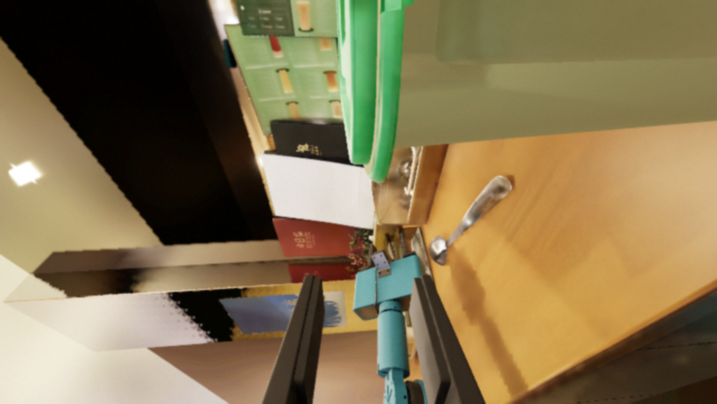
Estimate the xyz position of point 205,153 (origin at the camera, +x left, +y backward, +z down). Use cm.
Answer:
(52.7, -87.3, -16.6)

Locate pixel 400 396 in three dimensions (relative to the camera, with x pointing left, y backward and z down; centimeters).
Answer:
(-5.5, -33.4, 25.7)

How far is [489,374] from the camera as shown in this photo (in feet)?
1.354

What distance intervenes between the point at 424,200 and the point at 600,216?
40.3 cm

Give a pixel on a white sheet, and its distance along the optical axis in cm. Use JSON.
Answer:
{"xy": [288, 188], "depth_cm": 96.6}

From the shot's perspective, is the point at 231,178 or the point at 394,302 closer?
the point at 394,302

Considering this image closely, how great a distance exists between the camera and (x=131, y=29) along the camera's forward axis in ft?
2.081

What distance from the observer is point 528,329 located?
31.8 centimetres

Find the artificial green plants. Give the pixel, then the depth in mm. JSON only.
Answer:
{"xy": [364, 234], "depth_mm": 1062}

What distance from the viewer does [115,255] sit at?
3.859 ft

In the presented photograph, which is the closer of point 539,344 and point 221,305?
point 539,344

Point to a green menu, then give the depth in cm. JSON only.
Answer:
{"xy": [277, 79], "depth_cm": 72.8}

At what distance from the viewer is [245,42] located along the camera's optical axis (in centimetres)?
66.6

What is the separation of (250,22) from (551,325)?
837 mm

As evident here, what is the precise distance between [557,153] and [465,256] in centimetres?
26.2

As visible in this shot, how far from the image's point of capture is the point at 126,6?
0.605 meters

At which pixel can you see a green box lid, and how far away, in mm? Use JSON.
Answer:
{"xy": [363, 68], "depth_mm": 81}

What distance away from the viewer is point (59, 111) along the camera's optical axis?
0.748 m

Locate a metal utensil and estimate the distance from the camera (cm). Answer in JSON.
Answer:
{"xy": [494, 188], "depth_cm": 35.7}

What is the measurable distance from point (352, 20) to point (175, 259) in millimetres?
1490

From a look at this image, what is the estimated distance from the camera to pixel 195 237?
44.74 inches

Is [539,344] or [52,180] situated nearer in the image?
[539,344]
